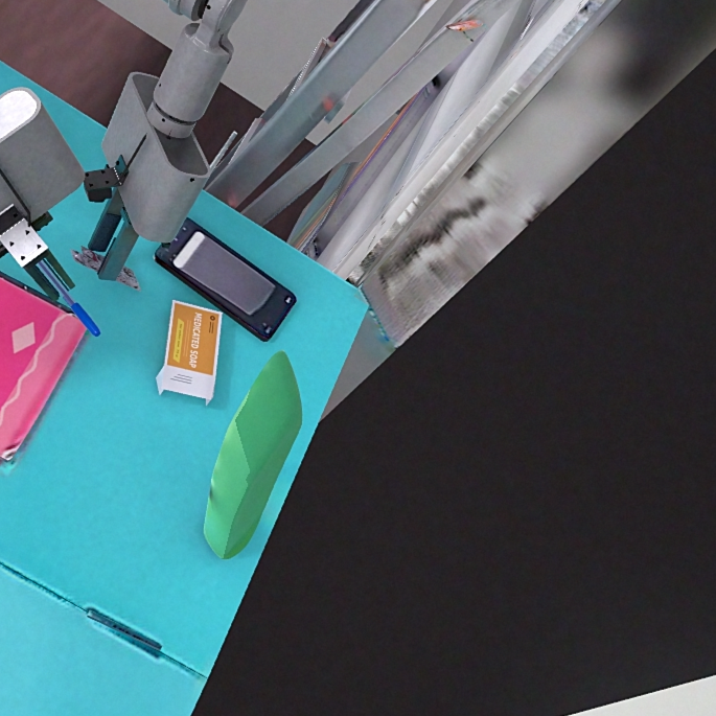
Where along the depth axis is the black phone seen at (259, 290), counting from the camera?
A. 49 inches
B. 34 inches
A
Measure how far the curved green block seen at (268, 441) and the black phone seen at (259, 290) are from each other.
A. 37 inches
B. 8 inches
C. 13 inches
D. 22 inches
C
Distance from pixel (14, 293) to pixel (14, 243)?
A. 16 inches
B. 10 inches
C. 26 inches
B
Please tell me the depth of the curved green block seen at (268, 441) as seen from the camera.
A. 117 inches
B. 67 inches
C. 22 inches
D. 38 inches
D
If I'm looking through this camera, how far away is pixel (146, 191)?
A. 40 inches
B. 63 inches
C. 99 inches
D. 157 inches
A
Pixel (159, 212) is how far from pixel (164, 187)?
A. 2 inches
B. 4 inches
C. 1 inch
C
